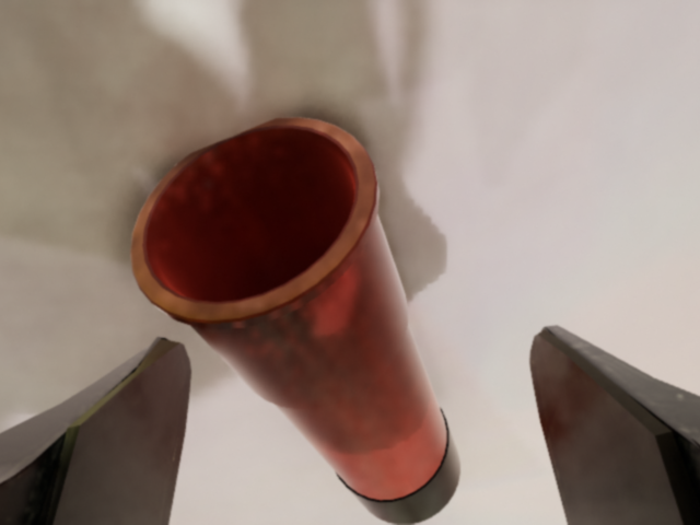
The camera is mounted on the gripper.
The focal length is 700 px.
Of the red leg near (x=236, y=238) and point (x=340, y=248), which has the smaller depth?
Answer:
point (x=340, y=248)
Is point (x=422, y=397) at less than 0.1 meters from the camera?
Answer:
no
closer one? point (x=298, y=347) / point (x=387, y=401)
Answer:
point (x=298, y=347)
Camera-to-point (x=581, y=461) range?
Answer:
approx. 0.120 meters
